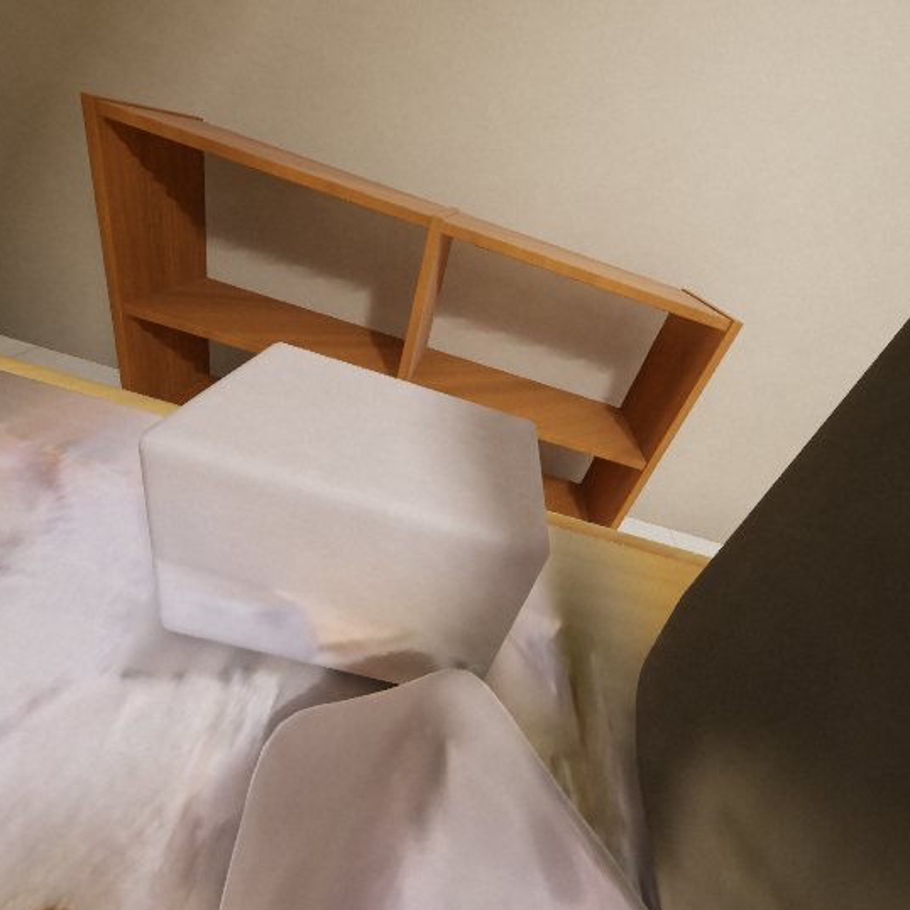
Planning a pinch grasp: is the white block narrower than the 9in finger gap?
Yes.

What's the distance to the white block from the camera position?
About 5.8in.

